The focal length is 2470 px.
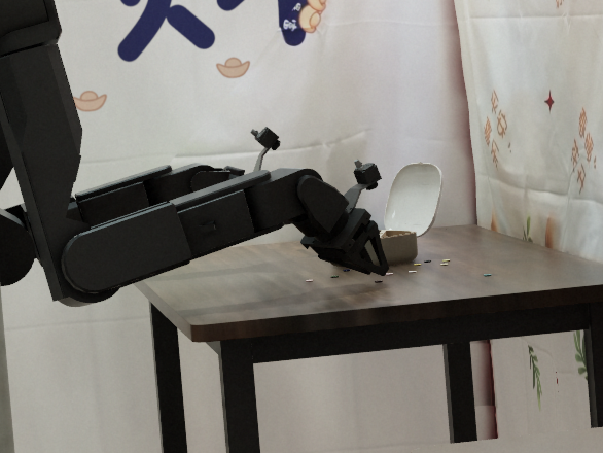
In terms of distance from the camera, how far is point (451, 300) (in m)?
3.154

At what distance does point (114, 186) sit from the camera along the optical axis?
12.048ft

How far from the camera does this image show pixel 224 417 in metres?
3.172

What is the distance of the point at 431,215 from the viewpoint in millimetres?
3697

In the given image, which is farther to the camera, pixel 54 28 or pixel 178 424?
pixel 178 424

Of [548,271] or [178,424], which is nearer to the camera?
[548,271]

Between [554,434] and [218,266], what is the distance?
67.73 inches

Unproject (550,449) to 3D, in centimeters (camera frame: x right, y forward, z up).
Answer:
(20.8, 207.2, -18.6)

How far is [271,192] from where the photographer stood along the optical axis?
3276 mm

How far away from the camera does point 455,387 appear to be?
411.5 centimetres

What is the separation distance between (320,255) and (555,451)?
1350mm

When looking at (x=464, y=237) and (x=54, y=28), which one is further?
(x=464, y=237)

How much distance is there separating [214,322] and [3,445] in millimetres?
312

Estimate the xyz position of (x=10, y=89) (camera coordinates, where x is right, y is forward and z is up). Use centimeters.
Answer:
(-37.4, 317.5, 17.7)

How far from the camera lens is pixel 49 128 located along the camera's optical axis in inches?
125.10

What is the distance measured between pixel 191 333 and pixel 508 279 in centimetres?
47.2

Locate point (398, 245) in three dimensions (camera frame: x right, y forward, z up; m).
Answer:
(0.143, 3.626, -0.028)

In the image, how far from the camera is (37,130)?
3.172 m

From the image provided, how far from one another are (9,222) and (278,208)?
52.4cm

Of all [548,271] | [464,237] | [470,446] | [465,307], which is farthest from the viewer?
[464,237]

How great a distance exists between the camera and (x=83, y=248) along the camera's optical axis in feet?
10.355

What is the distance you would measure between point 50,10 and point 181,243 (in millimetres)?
344

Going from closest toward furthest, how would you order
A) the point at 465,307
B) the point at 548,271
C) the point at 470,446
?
the point at 470,446, the point at 465,307, the point at 548,271
